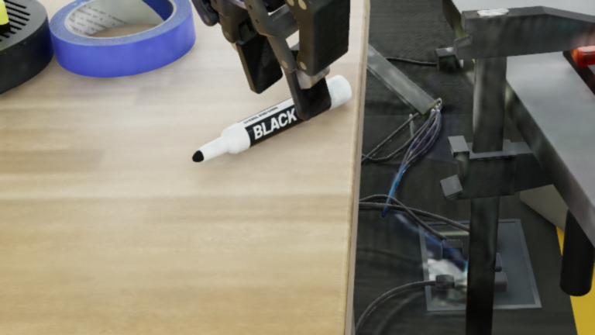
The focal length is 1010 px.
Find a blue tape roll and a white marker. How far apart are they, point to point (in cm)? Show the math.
Blue tape roll: at (74, 35), depth: about 70.8 cm
White marker: at (285, 114), depth: about 61.2 cm
Offset in the image plane: about 16.1 cm
Depth offset = 70.8 - 61.2 = 9.6 cm
Distance = sqrt(offset in the image plane^2 + depth offset^2) = sqrt(16.1^2 + 9.6^2) = 18.7 cm
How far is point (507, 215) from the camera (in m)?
1.791
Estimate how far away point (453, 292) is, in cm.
162.1
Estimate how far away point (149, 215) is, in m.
0.557
